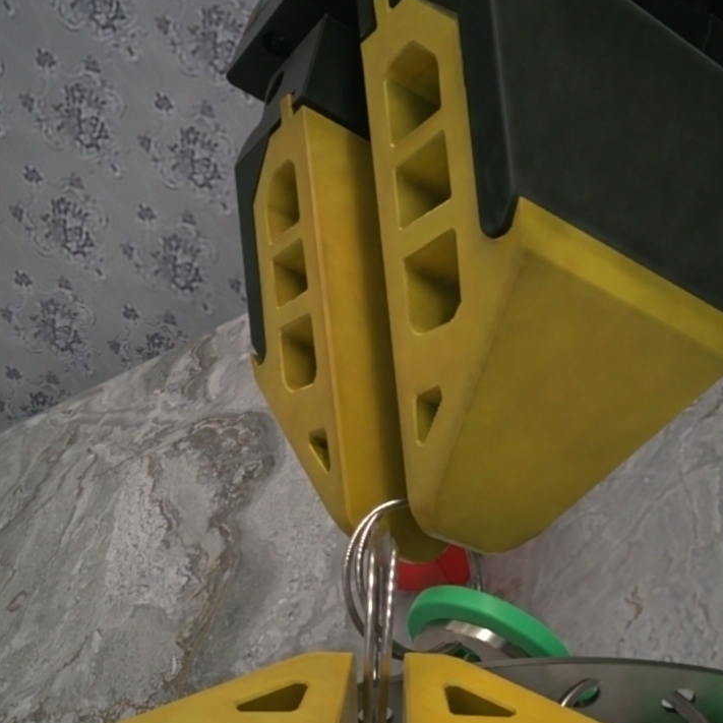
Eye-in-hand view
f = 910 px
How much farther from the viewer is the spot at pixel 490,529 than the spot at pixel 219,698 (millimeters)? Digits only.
28

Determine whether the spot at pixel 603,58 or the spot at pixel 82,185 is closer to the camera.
spot at pixel 603,58

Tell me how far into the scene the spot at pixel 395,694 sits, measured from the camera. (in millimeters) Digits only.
96

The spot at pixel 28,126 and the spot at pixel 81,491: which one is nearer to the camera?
spot at pixel 81,491

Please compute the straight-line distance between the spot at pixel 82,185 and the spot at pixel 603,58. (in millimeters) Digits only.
651

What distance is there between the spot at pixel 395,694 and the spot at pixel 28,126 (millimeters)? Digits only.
662

